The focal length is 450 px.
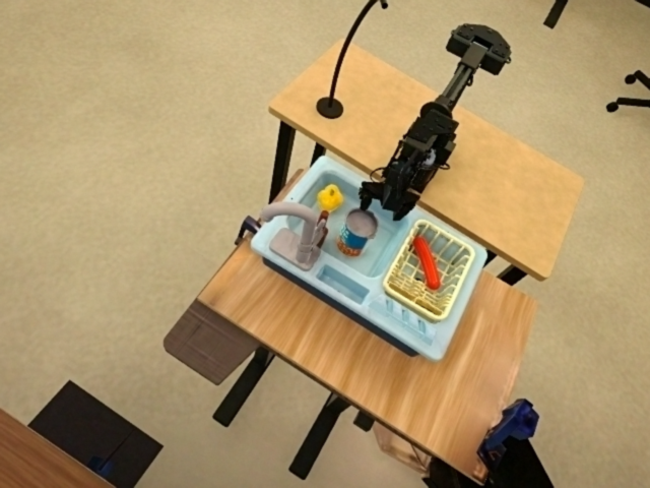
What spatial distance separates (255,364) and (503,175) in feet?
3.008

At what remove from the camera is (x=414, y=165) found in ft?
2.193

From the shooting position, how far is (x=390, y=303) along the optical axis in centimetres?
78.0

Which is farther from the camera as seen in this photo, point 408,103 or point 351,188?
point 408,103

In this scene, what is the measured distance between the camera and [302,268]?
784mm

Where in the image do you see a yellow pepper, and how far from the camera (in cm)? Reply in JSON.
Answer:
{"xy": [328, 197], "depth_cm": 87.7}

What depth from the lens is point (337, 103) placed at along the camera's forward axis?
1.164 metres

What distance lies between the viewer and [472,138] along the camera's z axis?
3.975ft

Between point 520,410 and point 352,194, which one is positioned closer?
point 520,410

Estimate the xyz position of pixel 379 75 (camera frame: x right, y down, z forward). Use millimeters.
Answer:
(154, -478, 1266)

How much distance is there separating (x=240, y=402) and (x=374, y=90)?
98.6cm

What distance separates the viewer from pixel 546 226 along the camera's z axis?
110.7 cm

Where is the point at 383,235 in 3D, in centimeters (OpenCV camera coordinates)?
(12.2, -1.8, 92.8)

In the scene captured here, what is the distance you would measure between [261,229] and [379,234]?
25.5 cm

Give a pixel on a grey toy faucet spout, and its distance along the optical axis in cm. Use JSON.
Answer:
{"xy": [294, 208], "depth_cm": 65.5}

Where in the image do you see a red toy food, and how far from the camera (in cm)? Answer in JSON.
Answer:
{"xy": [433, 279], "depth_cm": 85.6}

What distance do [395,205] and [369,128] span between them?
50.8cm

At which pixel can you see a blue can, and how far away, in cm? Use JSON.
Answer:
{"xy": [348, 243], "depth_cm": 85.1}

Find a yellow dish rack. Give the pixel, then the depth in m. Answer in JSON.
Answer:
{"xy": [425, 313], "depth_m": 0.788}

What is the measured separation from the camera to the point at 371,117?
1176 mm

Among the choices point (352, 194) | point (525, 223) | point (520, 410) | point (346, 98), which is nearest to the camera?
point (520, 410)

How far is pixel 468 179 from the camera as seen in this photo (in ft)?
3.720

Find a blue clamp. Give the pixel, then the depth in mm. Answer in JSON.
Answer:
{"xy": [519, 416], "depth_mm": 746}
